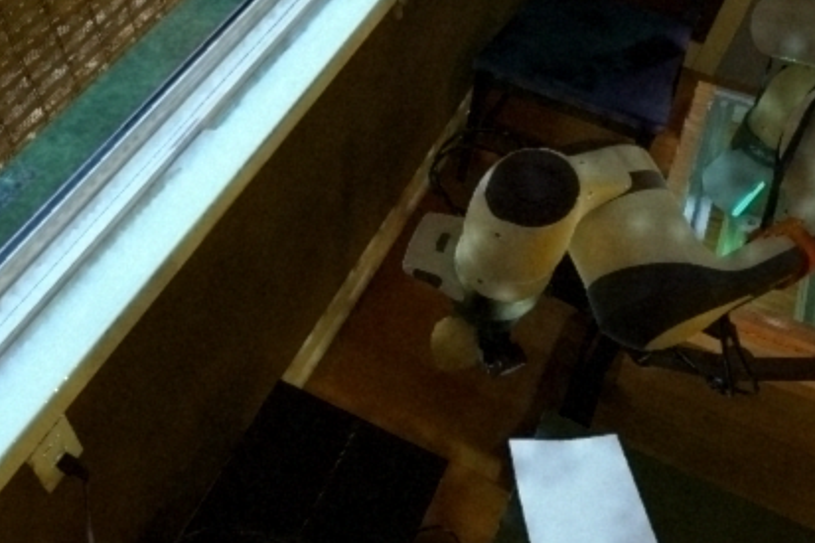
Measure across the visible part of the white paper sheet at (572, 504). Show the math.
Actual size ≈ 16.4 cm
Edges: (525, 515), (637, 490)
Size in pixels = √((637 − 525)² + (515 − 490)²) = 115 px
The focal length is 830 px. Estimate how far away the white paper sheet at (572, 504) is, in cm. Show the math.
Distance = focal length × actual size / size in pixels = 830 × 16.4 / 115 = 118.4 cm
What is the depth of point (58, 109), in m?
0.856
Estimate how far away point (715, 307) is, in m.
0.639
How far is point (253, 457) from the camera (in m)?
1.489
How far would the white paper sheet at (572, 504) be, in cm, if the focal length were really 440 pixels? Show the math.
Distance = focal length × actual size / size in pixels = 440 × 16.4 / 115 = 62.7 cm
